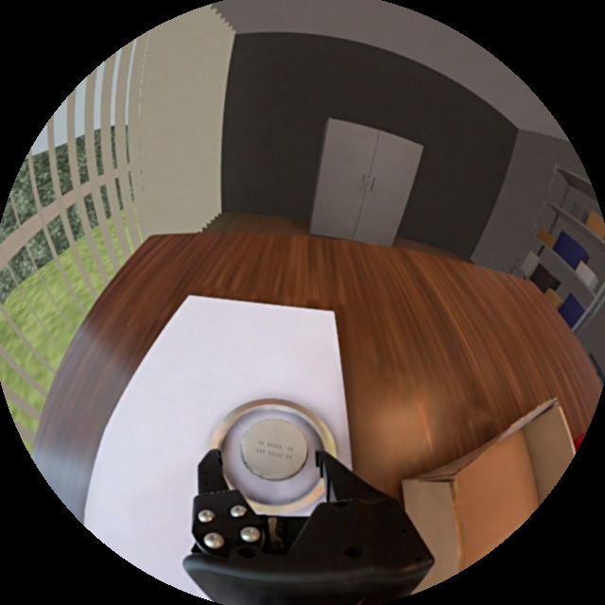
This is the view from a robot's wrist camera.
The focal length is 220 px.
depth from camera for the cream ring at pixel <301, 409>
=> approx. 154 mm
Ranking the surface at <438, 330> and the surface at <254, 328> by distance from the camera, which comes out farther?
=> the surface at <438, 330>
In the actual world, the surface at <161, 468> is how far from the surface at <164, 464>?
=> approx. 4 mm
What's the difference between how far the surface at <164, 464> is and how far the surface at <232, 527> is from the camera?
=> approx. 75 mm
